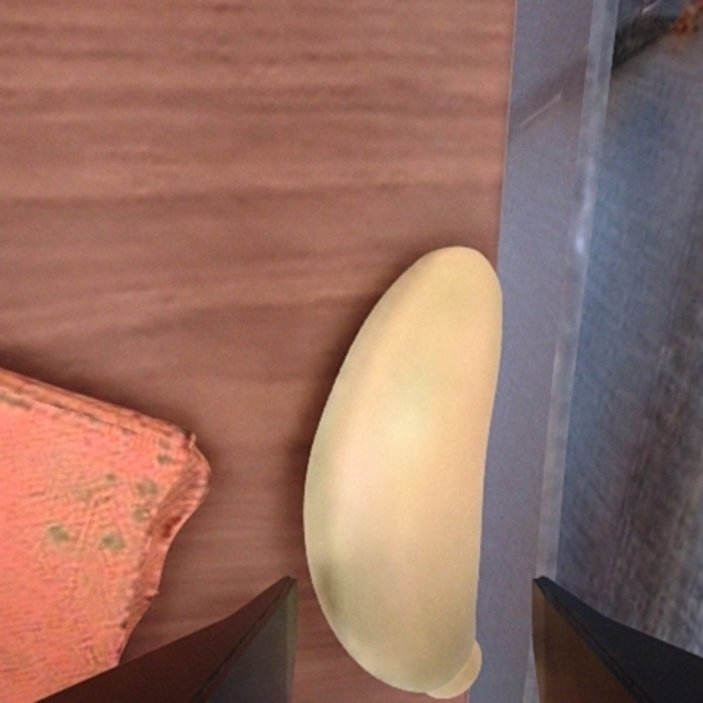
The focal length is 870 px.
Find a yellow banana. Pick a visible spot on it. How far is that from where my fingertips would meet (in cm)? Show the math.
Where the fingertips would meet: pixel (414, 611), depth ≈ 15.5 cm
Yellow banana: pixel (400, 558), depth ≈ 14.8 cm
Ahead = object depth - fingertip depth = 14.8 - 15.5 = -0.7 cm
Right of the fingertips ≈ -0.3 cm
Down from the fingertips ≈ -1.1 cm
Distance = √(ahead² + right² + down²) = √((-0.7)² + (-0.3)² + (-1.1)²) = 1.3 cm
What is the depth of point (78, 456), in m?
0.152
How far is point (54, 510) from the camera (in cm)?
15.5
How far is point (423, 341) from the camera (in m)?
0.144
